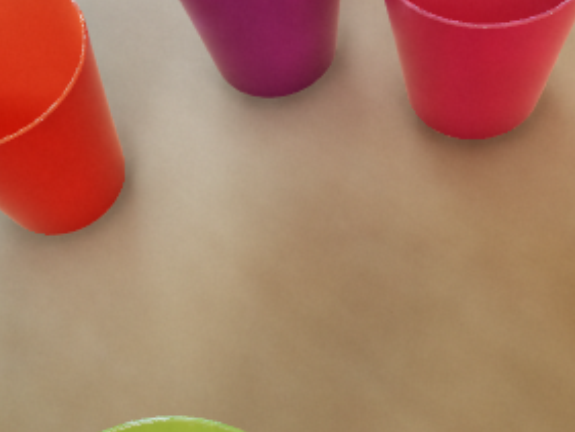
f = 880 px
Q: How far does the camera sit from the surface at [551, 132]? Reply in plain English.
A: Roughly 13.7 inches.
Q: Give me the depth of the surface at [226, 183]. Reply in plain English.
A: The camera is 14.0 inches from the surface at [226, 183].
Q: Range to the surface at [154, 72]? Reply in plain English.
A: About 15.3 inches.
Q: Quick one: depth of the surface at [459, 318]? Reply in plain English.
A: Looks like 12.5 inches.
